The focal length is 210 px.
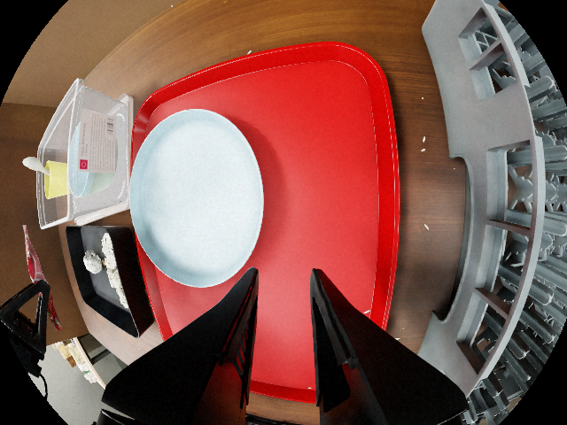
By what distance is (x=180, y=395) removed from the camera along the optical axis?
2.4 cm

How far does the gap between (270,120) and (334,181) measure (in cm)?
8.1

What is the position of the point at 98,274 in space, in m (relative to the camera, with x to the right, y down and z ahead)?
(-0.402, 0.136, 0.313)

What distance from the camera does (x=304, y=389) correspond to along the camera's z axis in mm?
207

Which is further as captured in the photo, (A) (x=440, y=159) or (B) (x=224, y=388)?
(A) (x=440, y=159)

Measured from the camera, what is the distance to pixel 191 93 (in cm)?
19.9

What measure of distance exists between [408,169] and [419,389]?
17.4 cm

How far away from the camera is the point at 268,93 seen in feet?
0.581

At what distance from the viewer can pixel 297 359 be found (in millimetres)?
203

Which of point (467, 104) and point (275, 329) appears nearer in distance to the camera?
point (467, 104)

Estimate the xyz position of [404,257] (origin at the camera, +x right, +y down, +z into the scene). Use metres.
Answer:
(0.111, 0.041, 0.167)

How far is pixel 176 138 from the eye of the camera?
20.6 cm

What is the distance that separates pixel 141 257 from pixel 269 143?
8.78 inches

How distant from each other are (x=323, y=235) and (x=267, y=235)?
0.169 ft

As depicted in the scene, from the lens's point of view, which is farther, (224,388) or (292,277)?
(292,277)

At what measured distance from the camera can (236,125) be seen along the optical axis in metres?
0.189

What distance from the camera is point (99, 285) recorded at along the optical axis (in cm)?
32.0
